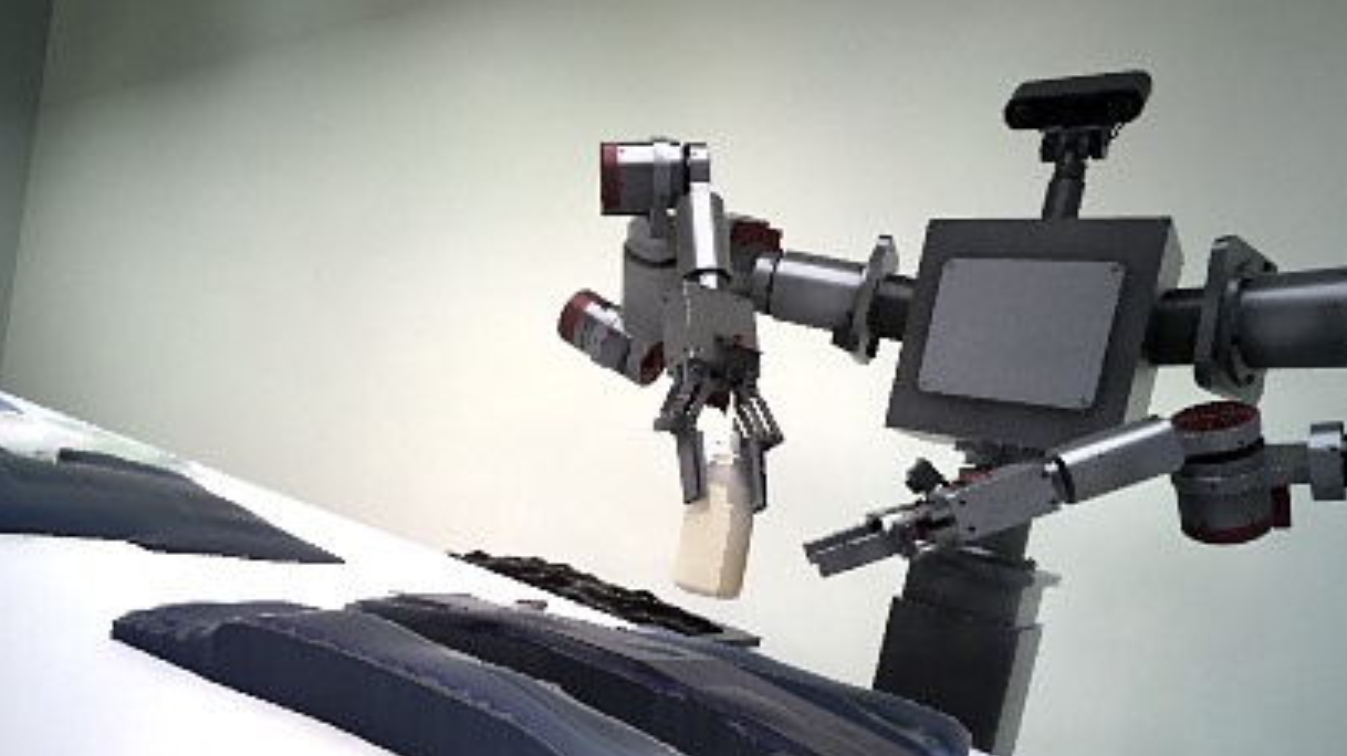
How long is the cream container @ (708, 548) please in meters? No need to be exact.
0.12 m
Let's figure out how wide the cream container @ (708, 548) is. I need it in meters. No need to be exact.
0.06 m
